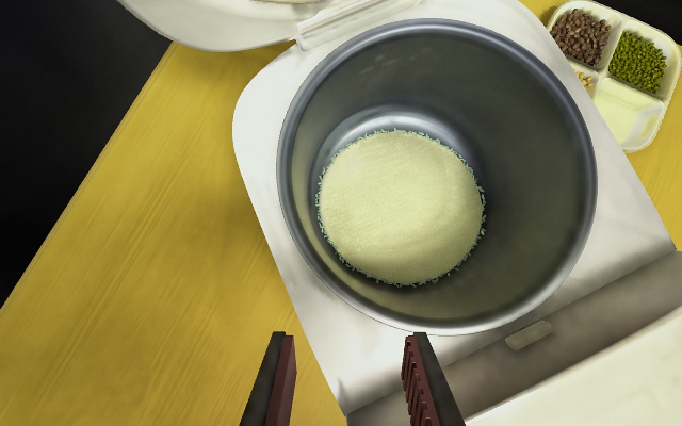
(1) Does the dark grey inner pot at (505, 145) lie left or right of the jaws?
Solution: The dark grey inner pot at (505, 145)? right.
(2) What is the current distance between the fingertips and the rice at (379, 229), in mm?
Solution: About 187 mm.
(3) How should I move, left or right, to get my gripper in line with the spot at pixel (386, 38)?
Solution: Going by the photo, right.
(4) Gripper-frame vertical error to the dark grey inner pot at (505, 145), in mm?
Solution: In the gripper frame, the vertical correction needed to align with the dark grey inner pot at (505, 145) is 34 mm up.
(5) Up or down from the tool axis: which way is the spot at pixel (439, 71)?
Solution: For pointing at the spot at pixel (439, 71), the required vertical shift in the end effector's frame is up.
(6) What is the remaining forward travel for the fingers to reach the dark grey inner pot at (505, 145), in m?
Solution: 0.190 m along the approach axis.
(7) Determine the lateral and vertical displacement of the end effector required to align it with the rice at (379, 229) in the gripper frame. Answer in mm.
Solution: Go 34 mm to the right and 44 mm down.
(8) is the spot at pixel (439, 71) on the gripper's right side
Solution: yes
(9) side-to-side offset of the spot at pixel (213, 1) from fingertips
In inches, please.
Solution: Just about 2.4 in to the left.
